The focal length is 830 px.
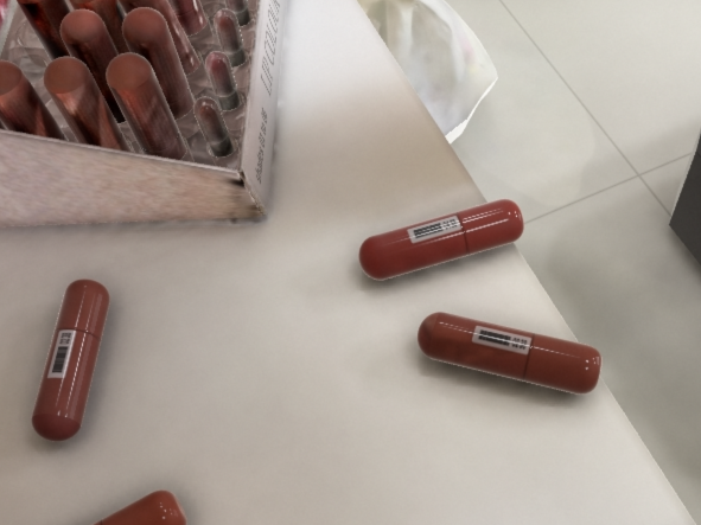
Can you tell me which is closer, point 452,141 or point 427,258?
point 427,258

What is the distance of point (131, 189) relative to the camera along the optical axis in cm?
41.6

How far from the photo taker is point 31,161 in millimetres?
401

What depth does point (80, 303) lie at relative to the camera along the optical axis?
390 millimetres

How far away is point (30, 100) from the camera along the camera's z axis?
403 millimetres

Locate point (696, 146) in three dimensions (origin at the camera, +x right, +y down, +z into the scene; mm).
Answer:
(573, -191, 1387)

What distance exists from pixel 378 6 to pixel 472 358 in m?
1.37

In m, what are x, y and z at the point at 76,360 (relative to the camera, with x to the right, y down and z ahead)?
(-0.124, 0.045, 0.375)

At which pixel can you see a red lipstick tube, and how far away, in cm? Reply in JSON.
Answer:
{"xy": [467, 352], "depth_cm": 35.6}

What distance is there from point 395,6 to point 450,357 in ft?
4.35

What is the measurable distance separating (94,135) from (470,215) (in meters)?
0.19

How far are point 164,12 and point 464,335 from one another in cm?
22.6

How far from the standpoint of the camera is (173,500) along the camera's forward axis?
0.34 m

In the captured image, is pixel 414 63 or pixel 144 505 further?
pixel 414 63

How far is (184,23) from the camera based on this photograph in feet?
1.56

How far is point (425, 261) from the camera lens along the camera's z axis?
1.279 ft

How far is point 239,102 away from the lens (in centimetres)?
44.8
